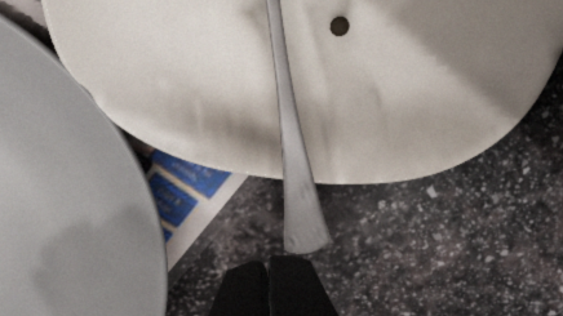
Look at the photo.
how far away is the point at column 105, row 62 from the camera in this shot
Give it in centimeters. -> 17.9 centimeters
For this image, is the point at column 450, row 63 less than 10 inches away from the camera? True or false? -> True
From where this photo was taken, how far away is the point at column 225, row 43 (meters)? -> 0.194 meters
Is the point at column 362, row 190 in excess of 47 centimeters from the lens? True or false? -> False
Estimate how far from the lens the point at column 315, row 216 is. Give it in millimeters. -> 208 millimeters
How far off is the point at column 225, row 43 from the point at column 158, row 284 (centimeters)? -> 10.8 centimeters
